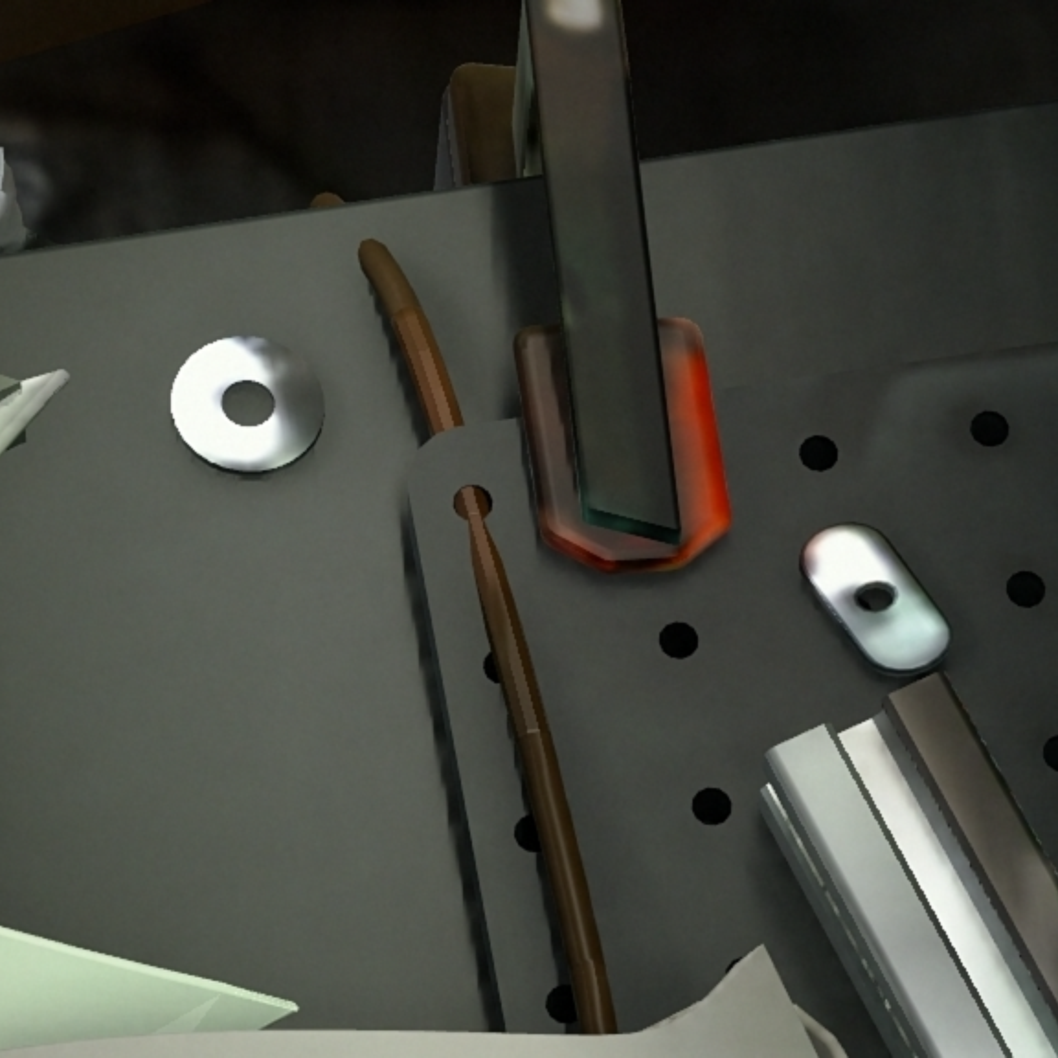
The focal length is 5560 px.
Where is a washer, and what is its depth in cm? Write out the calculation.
Pixel: (289, 368)
Edge pixels: (171, 405), (325, 405)
Size in pixels = 325 - 171 = 154 px
Actual size ≈ 2.2 cm
Depth = focal length · actual size / size in pixels = 5560 · 2.2 / 154 = 79.4 cm
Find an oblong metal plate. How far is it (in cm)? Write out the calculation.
Pixel: (897, 640)
Edge pixels: (822, 528), (927, 670)
Size in pixels = √((927 - 822)² + (670 - 528)²) = 177 px
Actual size ≈ 2.6 cm
Depth = focal length · actual size / size in pixels = 5560 · 2.6 / 177 = 81.7 cm
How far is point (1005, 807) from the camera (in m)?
0.75
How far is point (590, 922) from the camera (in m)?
0.76
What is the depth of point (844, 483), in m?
0.80
